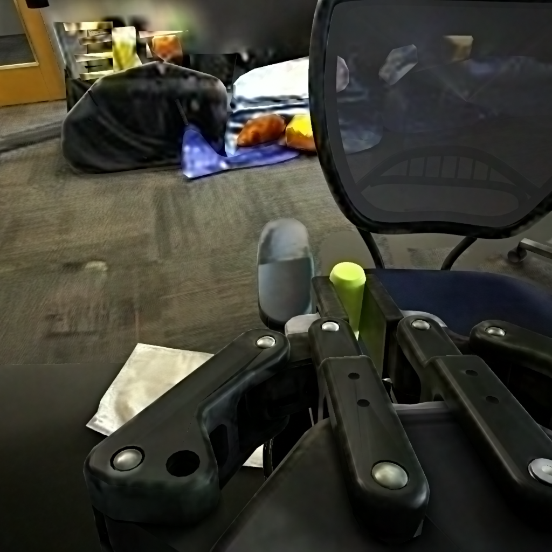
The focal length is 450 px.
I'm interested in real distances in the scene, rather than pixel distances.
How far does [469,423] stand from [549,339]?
0.154ft

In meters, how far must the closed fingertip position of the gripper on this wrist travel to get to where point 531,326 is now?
0.741

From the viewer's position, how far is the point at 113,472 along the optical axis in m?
0.077

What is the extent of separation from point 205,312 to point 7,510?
113.7 centimetres

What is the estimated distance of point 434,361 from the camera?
0.332 feet

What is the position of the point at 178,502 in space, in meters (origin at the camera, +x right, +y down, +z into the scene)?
(-0.016, 0.038, 0.075)

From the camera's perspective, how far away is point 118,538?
80mm

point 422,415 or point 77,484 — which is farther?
point 77,484

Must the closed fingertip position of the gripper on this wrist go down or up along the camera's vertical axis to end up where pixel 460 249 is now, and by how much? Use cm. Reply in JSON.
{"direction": "up", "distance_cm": 6.6}

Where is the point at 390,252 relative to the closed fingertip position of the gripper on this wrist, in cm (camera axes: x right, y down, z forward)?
(40.6, -9.7, 151.8)

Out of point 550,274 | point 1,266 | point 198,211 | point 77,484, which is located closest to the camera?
point 77,484

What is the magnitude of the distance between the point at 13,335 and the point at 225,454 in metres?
1.569

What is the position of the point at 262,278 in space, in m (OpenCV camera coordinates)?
(-0.020, 0.004, 0.666)

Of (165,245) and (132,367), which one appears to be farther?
(165,245)

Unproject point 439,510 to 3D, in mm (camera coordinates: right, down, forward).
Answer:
(26, 38, 72)

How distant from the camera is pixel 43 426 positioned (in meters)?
0.396

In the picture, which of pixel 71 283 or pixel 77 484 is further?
pixel 71 283

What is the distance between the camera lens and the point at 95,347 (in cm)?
137.9

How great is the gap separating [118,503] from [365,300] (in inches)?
4.12

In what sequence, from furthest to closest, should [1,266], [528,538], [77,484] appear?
[1,266] > [77,484] > [528,538]

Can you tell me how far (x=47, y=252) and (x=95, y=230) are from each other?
0.664ft

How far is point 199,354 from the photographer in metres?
0.449

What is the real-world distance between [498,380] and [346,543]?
4.8cm

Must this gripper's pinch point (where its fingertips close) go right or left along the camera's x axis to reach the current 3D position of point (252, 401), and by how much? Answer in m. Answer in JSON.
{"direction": "left", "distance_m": 0.032}

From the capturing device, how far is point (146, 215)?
1.947 meters

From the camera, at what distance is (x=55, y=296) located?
1564 mm

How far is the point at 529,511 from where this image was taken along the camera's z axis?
69 mm
